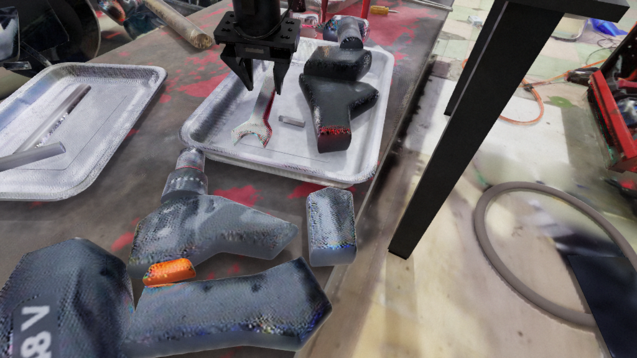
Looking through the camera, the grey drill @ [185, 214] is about 27.1 cm away.
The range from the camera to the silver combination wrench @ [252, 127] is 40.6 cm.
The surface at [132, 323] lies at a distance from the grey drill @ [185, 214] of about 9.9 cm.
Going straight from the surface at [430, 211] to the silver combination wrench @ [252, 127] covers 39.4 cm.
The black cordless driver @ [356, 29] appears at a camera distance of 49.3 cm.
